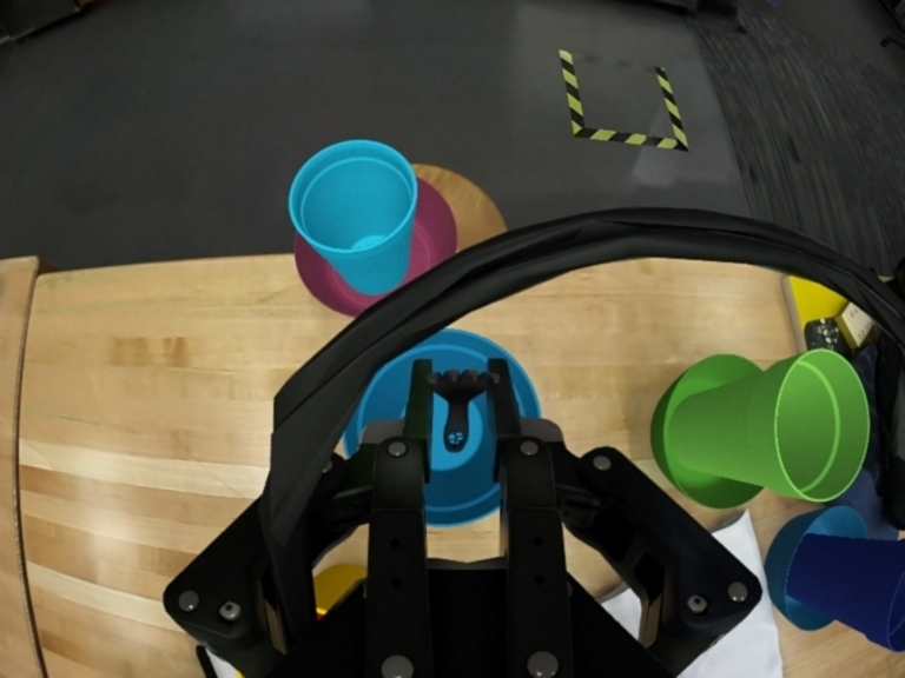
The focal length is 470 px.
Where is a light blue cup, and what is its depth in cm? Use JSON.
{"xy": [335, 208], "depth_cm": 30.9}
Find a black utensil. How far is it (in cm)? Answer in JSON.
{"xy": [468, 384], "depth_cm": 17.6}
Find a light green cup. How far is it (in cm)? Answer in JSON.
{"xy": [757, 420], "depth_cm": 21.8}
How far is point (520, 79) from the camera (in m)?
1.610
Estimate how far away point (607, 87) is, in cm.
163.1
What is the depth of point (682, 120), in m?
1.625
